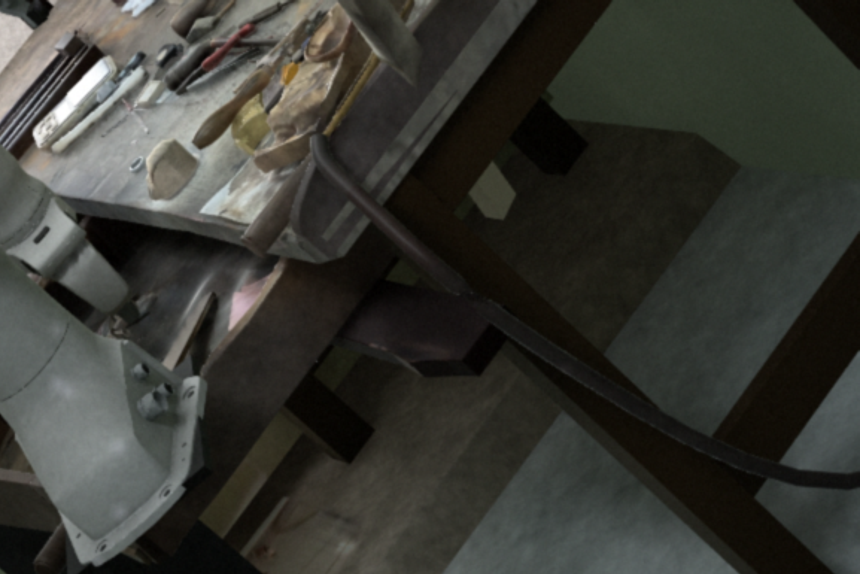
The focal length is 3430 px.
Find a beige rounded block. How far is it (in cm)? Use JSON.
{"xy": [167, 166], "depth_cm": 352.3}
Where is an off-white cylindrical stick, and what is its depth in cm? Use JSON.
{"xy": [118, 96], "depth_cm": 381.9}
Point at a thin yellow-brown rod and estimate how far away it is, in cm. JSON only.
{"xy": [355, 88], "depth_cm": 320.9}
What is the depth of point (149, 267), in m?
3.74
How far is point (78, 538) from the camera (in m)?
3.12
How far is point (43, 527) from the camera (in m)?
3.57
